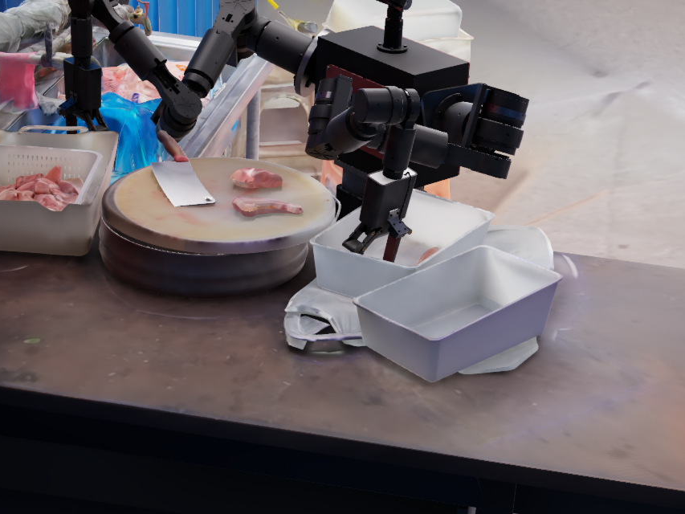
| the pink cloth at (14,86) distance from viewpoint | 3.58 m. |
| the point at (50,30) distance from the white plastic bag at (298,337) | 1.25 m. |
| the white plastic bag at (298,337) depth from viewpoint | 2.64 m. |
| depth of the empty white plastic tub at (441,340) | 2.50 m. |
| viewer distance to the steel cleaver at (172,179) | 3.01 m. |
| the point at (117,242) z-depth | 2.83 m. |
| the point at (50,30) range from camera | 3.52 m. |
